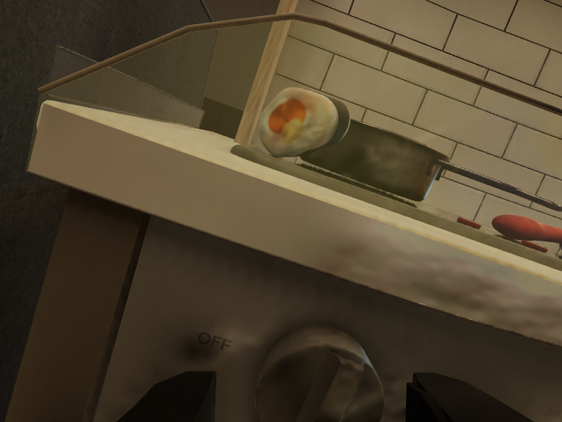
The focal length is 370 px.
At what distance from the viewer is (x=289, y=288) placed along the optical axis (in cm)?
12.2

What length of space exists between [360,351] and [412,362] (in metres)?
0.023

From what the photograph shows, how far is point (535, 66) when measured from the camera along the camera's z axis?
1.213 feet

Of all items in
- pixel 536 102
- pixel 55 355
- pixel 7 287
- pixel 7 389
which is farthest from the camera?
pixel 7 389

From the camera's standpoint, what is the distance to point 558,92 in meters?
0.374

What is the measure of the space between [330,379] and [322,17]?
1.134 ft

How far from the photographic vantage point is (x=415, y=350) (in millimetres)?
126

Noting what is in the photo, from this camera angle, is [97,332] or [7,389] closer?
[97,332]

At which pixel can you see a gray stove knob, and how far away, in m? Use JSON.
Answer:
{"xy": [310, 398], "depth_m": 0.109}

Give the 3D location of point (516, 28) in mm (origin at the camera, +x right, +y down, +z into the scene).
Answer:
(228, -176, 363)

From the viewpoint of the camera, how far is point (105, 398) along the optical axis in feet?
0.419

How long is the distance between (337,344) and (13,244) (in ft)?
1.158

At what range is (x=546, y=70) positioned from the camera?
370mm

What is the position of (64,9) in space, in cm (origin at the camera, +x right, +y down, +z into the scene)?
(-19.1, -17.7, 32.7)

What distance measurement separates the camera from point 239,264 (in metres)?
0.120

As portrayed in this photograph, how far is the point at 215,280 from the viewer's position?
0.121 meters

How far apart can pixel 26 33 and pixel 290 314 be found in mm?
313
